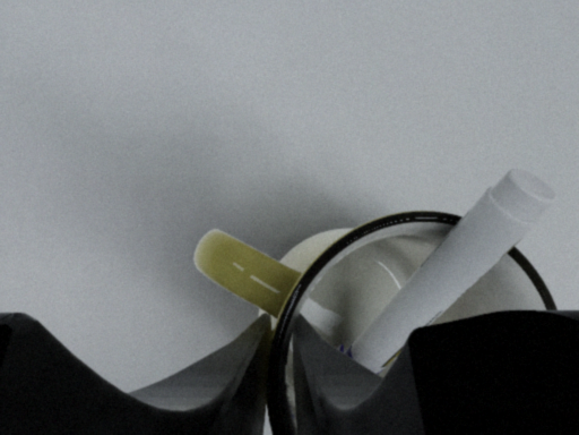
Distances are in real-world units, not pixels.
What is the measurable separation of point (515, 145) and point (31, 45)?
0.915ft

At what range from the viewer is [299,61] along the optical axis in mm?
203

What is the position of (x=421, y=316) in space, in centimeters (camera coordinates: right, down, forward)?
(4.3, 3.2, 11.6)

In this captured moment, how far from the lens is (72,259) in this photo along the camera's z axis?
168 millimetres

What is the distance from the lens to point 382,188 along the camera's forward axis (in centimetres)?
20.7

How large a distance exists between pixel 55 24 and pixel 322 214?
16.5 cm

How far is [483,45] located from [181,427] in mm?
274

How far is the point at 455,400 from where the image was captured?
2.7 centimetres

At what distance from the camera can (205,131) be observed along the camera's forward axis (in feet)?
0.616

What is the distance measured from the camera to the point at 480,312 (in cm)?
14.1

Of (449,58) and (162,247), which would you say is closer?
(162,247)

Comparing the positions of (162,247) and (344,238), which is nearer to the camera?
(344,238)

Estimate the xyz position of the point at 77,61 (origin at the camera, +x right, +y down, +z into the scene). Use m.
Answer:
(-0.105, -0.077, 0.177)

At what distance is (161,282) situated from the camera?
17.6 cm

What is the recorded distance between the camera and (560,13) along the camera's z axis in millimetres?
249

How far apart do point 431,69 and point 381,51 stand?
1.35 inches
